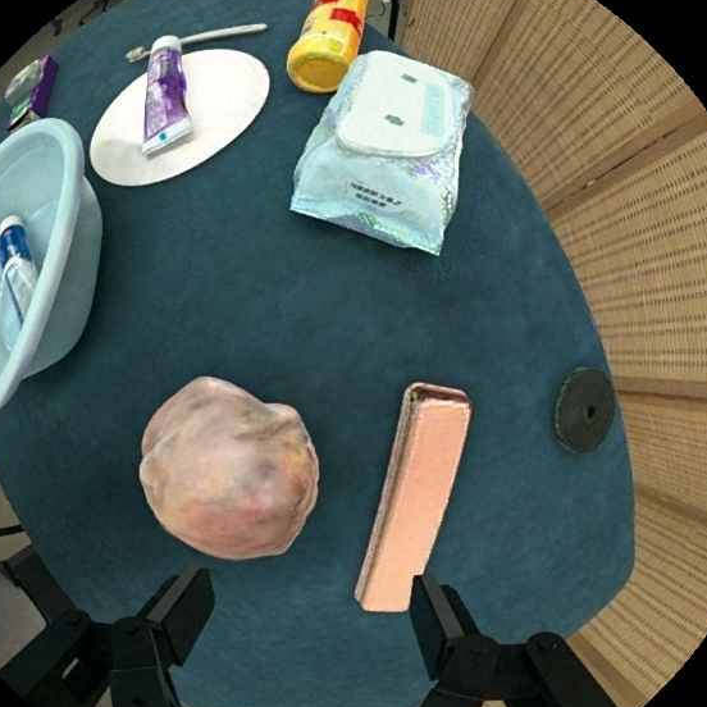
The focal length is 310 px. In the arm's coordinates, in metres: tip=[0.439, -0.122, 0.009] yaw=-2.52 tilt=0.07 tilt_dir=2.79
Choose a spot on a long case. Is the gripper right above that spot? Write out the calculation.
Long case: pixel (415, 486)
Spot straight below the gripper: (314, 502)
Error right in the picture ≈ 0.071 m
Error up in the picture ≈ -0.003 m
Picture right, in the arm's axes = (cos(yaw), sin(yaw)) = (cos(-2.52), sin(-2.52)) = (-0.813, -0.582)
Picture up, in the arm's axes = (-sin(yaw), cos(yaw)) = (0.582, -0.813)
Move = error right * picture right + error up * picture up = 0.071 * (-0.813, -0.582) + (-0.003) * (0.582, -0.813) = (-0.059, -0.039) m
New position = tip + move = (0.439, -0.122) + (-0.059, -0.039) = (0.380, -0.161) m
Length of the move = sqrt((-0.059)^2 + (-0.039)^2) = 0.071 m
Lined up (within 0.02 m)? 0.071 >= 0.02, so no
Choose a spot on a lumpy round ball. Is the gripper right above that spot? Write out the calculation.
Lumpy round ball: pixel (204, 456)
Spot straight below the gripper: (314, 502)
Error right in the picture ≈ -0.057 m
Error up in the picture ≈ 0.037 m
Picture right, in the arm's axes = (cos(yaw), sin(yaw)) = (cos(-2.52), sin(-2.52)) = (-0.813, -0.582)
Picture up, in the arm's axes = (-sin(yaw), cos(yaw)) = (0.582, -0.813)
Move = error right * picture right + error up * picture up = -0.057 * (-0.813, -0.582) + 0.037 * (0.582, -0.813) = (0.068, 0.003) m
New position = tip + move = (0.439, -0.122) + (0.068, 0.003) = (0.507, -0.119) m
Length of the move = sqrt(0.068^2 + 0.003^2) = 0.068 m
Lined up (within 0.02 m)? 0.068 >= 0.02, so no
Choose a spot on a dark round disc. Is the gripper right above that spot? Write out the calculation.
Dark round disc: pixel (587, 423)
Spot straight below the gripper: (314, 502)
Error right in the picture ≈ 0.246 m
Error up in the picture ≈ 0.031 m
Picture right, in the arm's axes = (cos(yaw), sin(yaw)) = (cos(-2.52), sin(-2.52)) = (-0.813, -0.582)
Picture up, in the arm's axes = (-sin(yaw), cos(yaw)) = (0.582, -0.813)
Move = error right * picture right + error up * picture up = 0.246 * (-0.813, -0.582) + 0.031 * (0.582, -0.813) = (-0.182, -0.168) m
New position = tip + move = (0.439, -0.122) + (-0.182, -0.168) = (0.257, -0.290) m
Length of the move = sqrt((-0.182)^2 + (-0.168)^2) = 0.248 m
Lined up (within 0.02 m)? 0.248 >= 0.02, so no
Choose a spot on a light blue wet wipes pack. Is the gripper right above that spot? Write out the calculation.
Light blue wet wipes pack: pixel (360, 141)
Spot straight below the gripper: (314, 502)
Error right in the picture ≈ 0.026 m
Error up in the picture ≈ 0.217 m
Picture right, in the arm's axes = (cos(yaw), sin(yaw)) = (cos(-2.52), sin(-2.52)) = (-0.813, -0.582)
Picture up, in the arm's axes = (-sin(yaw), cos(yaw)) = (0.582, -0.813)
Move = error right * picture right + error up * picture up = 0.026 * (-0.813, -0.582) + 0.217 * (0.582, -0.813) = (0.105, -0.192) m
New position = tip + move = (0.439, -0.122) + (0.105, -0.192) = (0.544, -0.314) m
Length of the move = sqrt(0.105^2 + (-0.192)^2) = 0.219 m
Lined up (within 0.02 m)? 0.219 >= 0.02, so no
